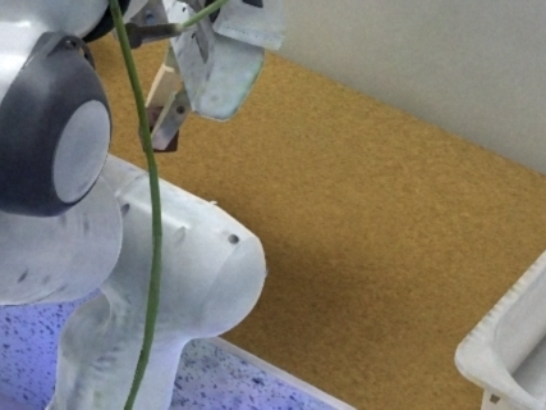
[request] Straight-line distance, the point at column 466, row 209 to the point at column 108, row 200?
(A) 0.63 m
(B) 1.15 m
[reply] A
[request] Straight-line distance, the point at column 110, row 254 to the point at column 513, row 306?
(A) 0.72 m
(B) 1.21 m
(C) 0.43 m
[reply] C
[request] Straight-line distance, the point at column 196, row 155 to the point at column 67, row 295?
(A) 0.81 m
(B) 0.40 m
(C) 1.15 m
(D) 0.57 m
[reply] D
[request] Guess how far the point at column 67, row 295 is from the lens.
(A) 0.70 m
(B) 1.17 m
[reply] B
